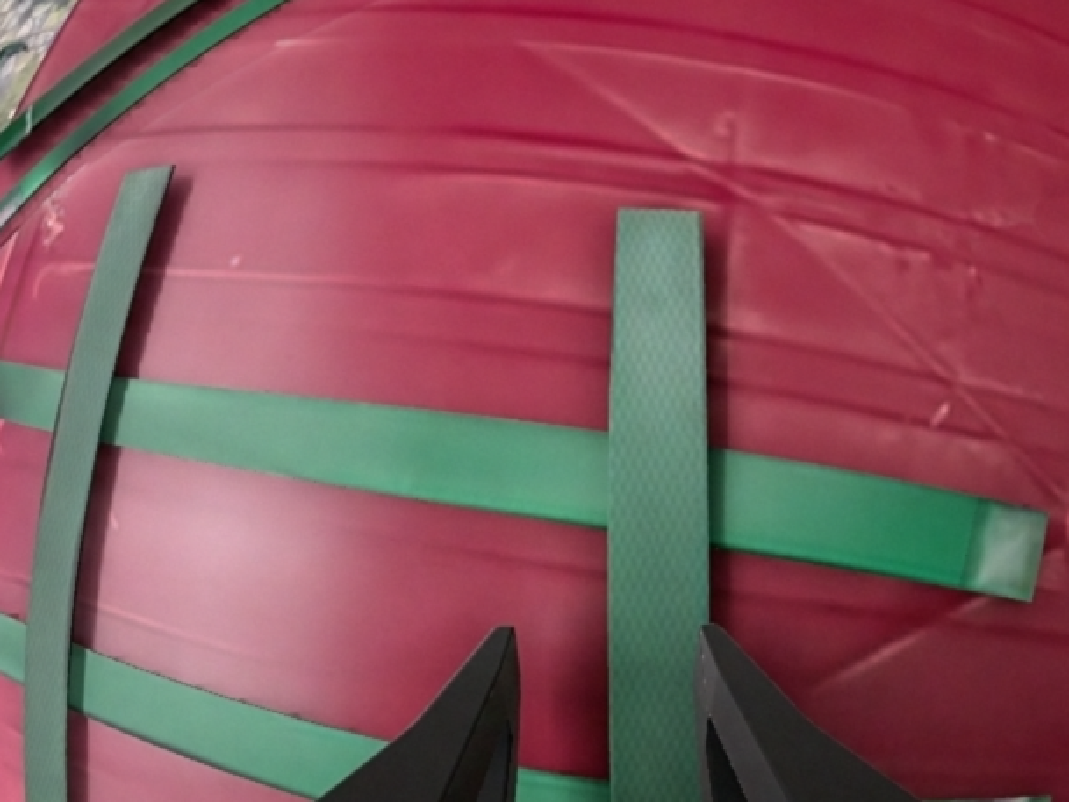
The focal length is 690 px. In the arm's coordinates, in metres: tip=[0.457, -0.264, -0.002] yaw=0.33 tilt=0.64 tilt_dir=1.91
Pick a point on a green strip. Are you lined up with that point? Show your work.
Green strip: at (662, 286)
Where the gripper would land if it went straight down: (606, 644)
Error right in the picture ≈ 0.010 m
Error up in the picture ≈ 0.064 m
Picture right, in the arm's axes = (cos(yaw), sin(yaw)) = (cos(0.33), sin(0.33)) = (0.946, 0.324)
Picture up, in the arm's axes = (-sin(yaw), cos(yaw)) = (-0.324, 0.946)
Move = error right × picture right + error up × picture up = 0.010 × (0.946, 0.324) + 0.064 × (-0.324, 0.946) = (-0.011, 0.064) m
Target = tip + move = (0.457, -0.264) + (-0.011, 0.064) = (0.446, -0.200) m
Length of the move = √((-0.011)² + 0.064²) = 0.065 m
Lined up (within 0.02 m)? 0.065 ≥ 0.02, so no
